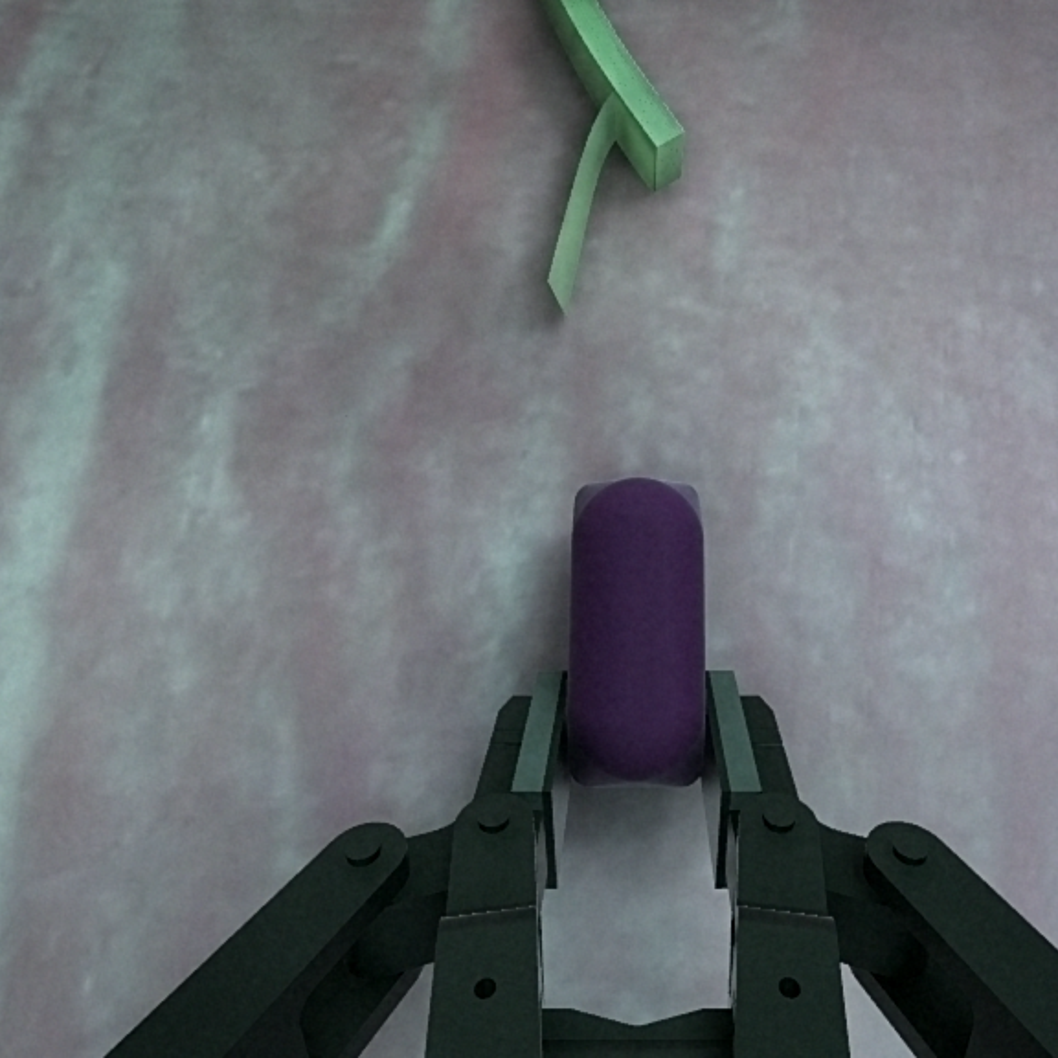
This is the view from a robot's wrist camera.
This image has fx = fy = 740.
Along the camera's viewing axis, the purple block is 13.0 cm out.
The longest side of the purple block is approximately 5.6 cm.
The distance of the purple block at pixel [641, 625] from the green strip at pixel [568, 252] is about 11.0 cm.
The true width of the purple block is 2.5 cm.
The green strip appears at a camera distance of 19.3 cm.
